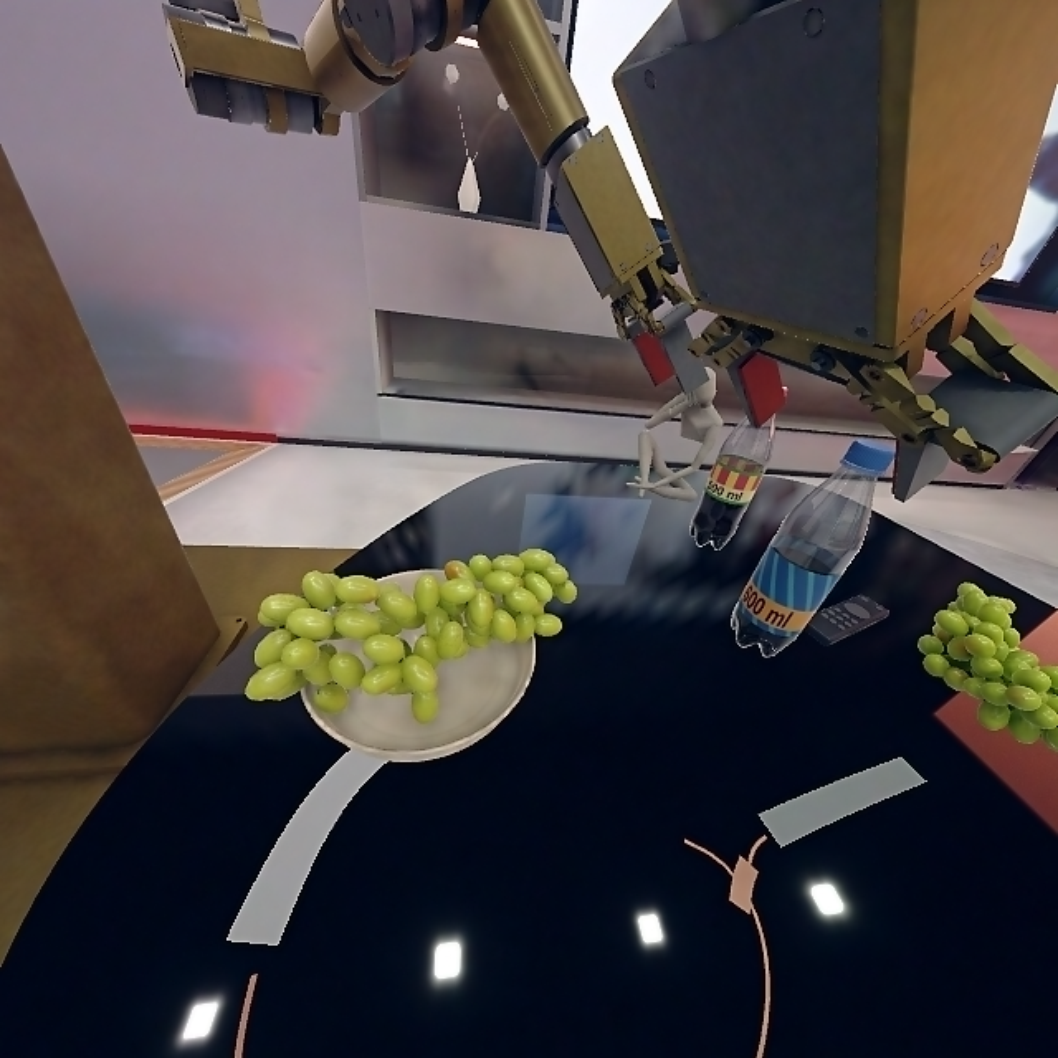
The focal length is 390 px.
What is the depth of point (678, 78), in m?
0.108
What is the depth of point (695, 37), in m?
0.096
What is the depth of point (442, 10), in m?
0.265
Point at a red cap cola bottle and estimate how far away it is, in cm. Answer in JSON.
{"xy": [721, 513], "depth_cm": 55.3}
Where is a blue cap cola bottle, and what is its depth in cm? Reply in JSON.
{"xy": [771, 609], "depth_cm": 38.6}
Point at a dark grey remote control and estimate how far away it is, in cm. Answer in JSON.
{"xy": [843, 612], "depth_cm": 48.4}
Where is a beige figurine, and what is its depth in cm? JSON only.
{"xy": [696, 404], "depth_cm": 68.0}
